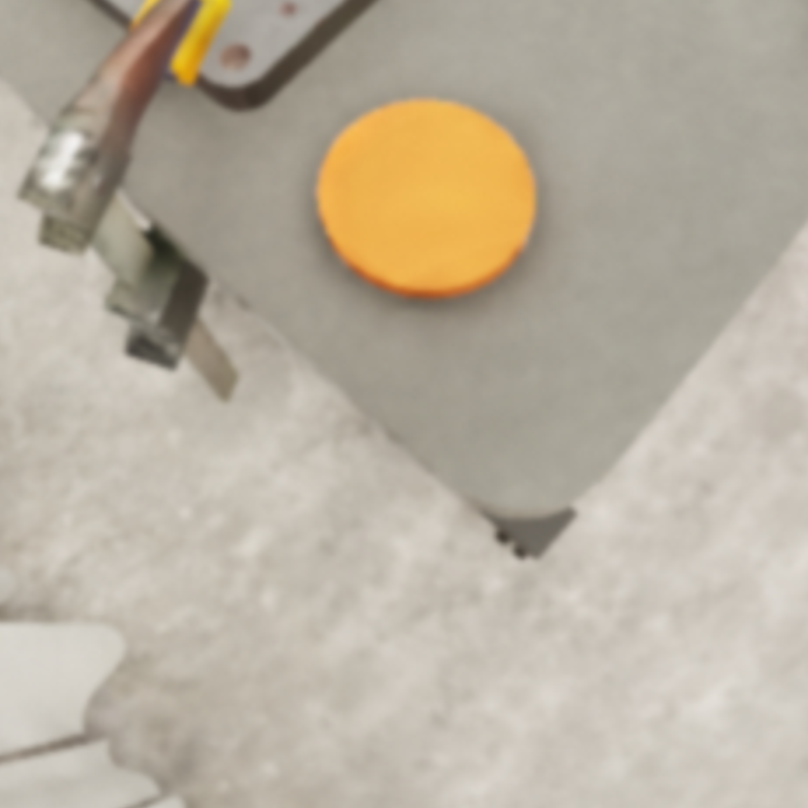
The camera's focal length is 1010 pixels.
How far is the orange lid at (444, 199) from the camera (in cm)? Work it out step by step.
Actual size ~ 6.8 cm
Opposite edges: (319, 199), (535, 199)
Apparent size = 535 - 319 = 216 px
Depth = focal length * actual size / apparent size = 1010 * 6.8 / 216 = 31.8 cm
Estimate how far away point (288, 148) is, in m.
0.335
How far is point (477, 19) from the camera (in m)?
0.348
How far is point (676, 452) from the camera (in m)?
1.190
